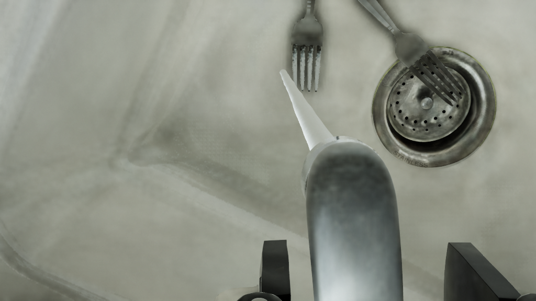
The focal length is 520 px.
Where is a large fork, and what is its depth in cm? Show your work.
Position in the image: (409, 46)
Edges: (398, 58), (421, 38)
Size in pixels = sqrt((421 - 398)**2 + (58 - 38)**2) = 30 px
Actual size ~ 2.7 cm
Depth = focal length * actual size / size in pixels = 520 * 2.7 / 30 = 46.8 cm
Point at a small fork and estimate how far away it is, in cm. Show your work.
Position in the image: (310, 31)
Edges: (291, 44), (321, 46)
Size in pixels = sqrt((321 - 291)**2 + (46 - 44)**2) = 30 px
Actual size ~ 2.7 cm
Depth = focal length * actual size / size in pixels = 520 * 2.7 / 30 = 46.8 cm
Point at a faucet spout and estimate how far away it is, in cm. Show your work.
Position in the image: (363, 198)
Edges: (302, 191), (391, 177)
Size in pixels = sqrt((391 - 302)**2 + (191 - 177)**2) = 90 px
Actual size ~ 2.6 cm
Depth = focal length * actual size / size in pixels = 520 * 2.6 / 90 = 15.0 cm
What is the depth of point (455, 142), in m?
0.508
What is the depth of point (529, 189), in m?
0.496
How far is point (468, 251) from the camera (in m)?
0.151
